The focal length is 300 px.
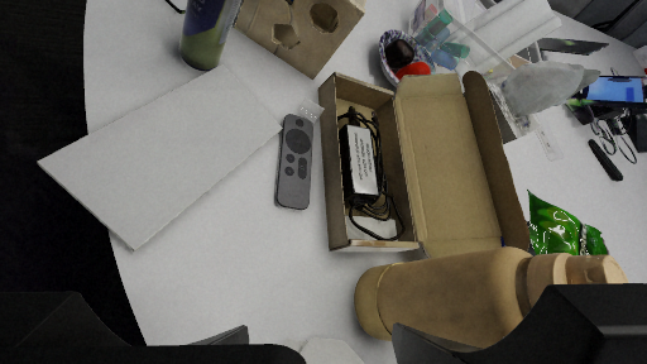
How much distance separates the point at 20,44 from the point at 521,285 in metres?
1.448

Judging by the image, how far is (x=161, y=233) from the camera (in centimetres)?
31.1

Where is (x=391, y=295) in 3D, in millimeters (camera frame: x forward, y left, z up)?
(340, -76, -127)

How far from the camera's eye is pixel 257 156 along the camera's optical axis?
0.396m

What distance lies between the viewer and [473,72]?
1.664ft

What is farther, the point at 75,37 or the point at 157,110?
the point at 75,37

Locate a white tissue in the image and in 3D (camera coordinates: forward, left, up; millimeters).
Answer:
(545,89), at (476, -349, 146)

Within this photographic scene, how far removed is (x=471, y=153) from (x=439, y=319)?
294mm

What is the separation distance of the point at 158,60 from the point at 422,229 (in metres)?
0.416

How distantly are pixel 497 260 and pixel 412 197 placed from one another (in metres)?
0.204

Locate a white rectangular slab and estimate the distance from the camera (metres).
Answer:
(119,169), 0.302 metres

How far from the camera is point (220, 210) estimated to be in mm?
349

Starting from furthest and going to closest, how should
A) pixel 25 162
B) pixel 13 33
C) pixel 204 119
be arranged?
pixel 13 33
pixel 25 162
pixel 204 119

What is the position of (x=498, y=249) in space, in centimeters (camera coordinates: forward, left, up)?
(27.2, -15.8, -6.1)

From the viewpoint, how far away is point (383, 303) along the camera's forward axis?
1.140ft

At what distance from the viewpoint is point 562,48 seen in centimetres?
90.0

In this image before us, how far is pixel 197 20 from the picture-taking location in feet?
1.068

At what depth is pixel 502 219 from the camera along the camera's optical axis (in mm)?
441

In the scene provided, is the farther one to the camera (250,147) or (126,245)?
(250,147)
